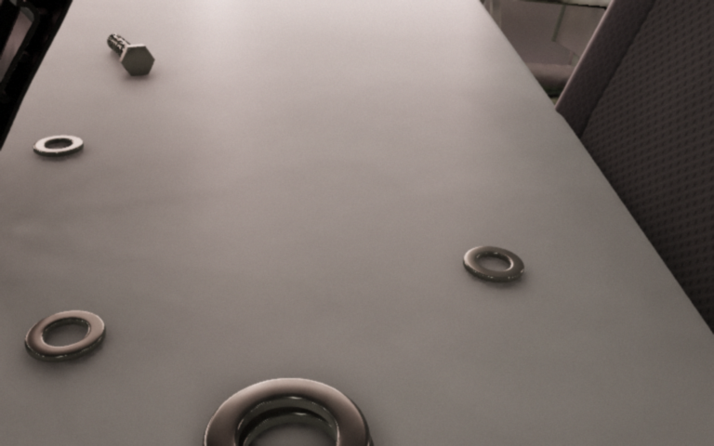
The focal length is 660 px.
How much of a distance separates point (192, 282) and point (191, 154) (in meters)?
0.096

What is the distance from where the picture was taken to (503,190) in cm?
26.7

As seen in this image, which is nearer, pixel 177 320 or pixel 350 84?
pixel 177 320

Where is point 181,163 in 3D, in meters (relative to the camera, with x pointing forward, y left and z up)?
(0.273, 0.072, 0.024)

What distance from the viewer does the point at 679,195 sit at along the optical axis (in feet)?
0.873

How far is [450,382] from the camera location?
0.168 meters

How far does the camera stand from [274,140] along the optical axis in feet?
0.985

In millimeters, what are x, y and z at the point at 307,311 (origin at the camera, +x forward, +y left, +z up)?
(190, 14, -25)

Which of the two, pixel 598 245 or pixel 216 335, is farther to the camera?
pixel 598 245

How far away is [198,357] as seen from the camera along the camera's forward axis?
6.74 inches

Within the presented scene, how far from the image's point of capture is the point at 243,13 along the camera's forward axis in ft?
1.721

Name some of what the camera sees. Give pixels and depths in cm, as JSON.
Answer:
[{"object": "small silver washer", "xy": [46, 324], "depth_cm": 17.5}, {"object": "small silver bolt", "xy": [138, 59], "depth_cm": 36.6}, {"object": "large silver washer", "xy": [358, 429], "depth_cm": 14.4}]

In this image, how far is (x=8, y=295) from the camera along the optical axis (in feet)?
0.622

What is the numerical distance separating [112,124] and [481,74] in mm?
220

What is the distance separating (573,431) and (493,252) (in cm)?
7.6

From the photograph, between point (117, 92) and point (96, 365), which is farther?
point (117, 92)

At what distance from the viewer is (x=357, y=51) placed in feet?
1.451

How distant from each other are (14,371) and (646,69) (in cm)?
27.7
